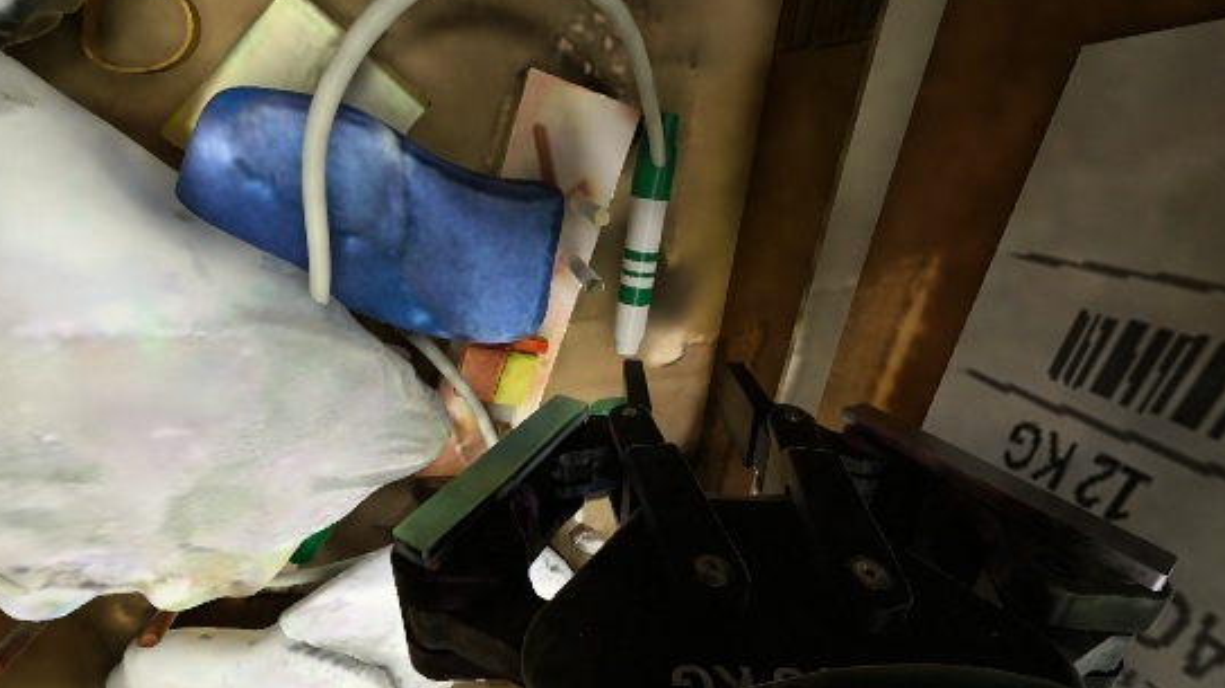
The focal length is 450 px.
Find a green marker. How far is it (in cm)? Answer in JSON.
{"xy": [644, 208], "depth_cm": 21.2}
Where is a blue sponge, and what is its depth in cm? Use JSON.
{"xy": [400, 256], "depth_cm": 16.3}
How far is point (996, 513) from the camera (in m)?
0.092
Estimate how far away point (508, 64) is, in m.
0.187
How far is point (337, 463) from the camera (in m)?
0.177
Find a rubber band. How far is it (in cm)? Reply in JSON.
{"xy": [91, 34], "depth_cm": 14.9}
